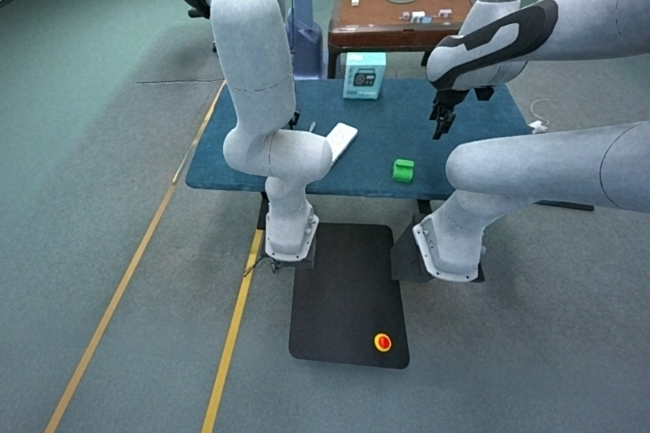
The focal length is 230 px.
Question: The turquoise product box near column 367, row 71 width?
(A) 8.7 cm
(B) 4.6 cm
(C) 16.6 cm
Answer: (C)

Question: what is distance of the turquoise product box near column 367, row 71 to the camera
(A) 230.2 cm
(B) 155.0 cm
(C) 104.3 cm
(D) 341.9 cm
Answer: (C)

